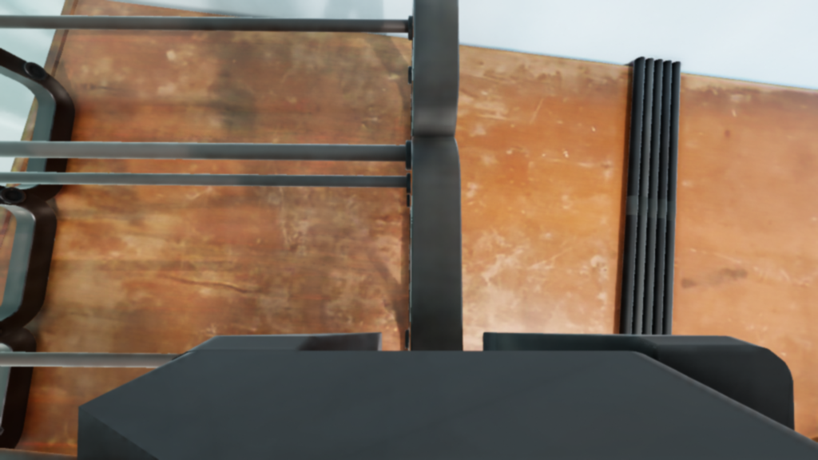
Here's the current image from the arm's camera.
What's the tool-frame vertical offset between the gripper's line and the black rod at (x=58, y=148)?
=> Up: 4 inches
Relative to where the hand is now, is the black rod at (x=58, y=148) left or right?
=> Left
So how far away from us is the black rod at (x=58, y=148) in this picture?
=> 6 inches
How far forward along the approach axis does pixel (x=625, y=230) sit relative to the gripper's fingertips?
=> 8 inches
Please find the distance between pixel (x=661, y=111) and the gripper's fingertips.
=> 17 inches
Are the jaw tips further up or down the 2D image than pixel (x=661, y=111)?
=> Down
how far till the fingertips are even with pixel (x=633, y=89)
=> 8 inches
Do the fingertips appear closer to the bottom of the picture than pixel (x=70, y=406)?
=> No
